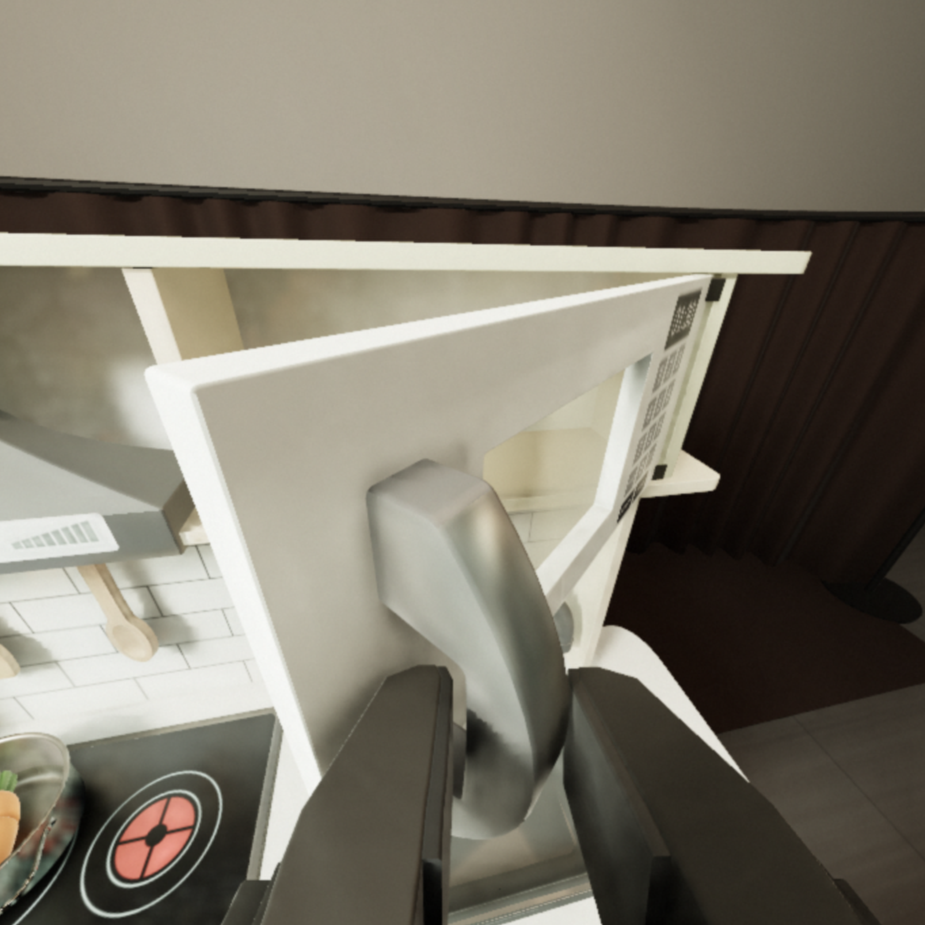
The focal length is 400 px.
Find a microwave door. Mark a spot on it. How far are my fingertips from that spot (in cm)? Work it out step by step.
Where the fingertips would meet: pixel (507, 711), depth ≈ 7.8 cm
Microwave door: pixel (505, 486), depth ≈ 11.4 cm
Forward = object depth - fingertip depth = 11.4 - 7.8 = 3.6 cm
Right of the fingertips ≈ 0.3 cm
Down from the fingertips ≈ -4.4 cm
Distance = √(forward² + right² + down²) = √(3.6² + 0.3² + (-4.4)²) = 5.7 cm
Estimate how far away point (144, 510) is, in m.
0.204
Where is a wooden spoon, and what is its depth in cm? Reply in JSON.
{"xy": [139, 643], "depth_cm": 34.5}
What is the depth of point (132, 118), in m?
1.042
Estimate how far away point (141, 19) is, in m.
0.963
